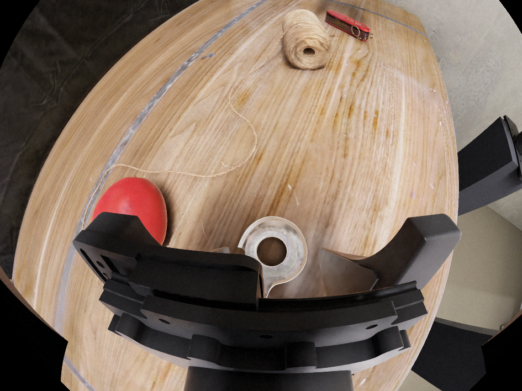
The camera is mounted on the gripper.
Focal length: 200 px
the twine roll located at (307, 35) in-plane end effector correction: Right: 4.0 cm, up: 18.8 cm
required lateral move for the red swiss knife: Right
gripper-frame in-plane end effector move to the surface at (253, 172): Left: 2.3 cm, up: 3.1 cm
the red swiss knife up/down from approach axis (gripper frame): Up: 24.2 cm
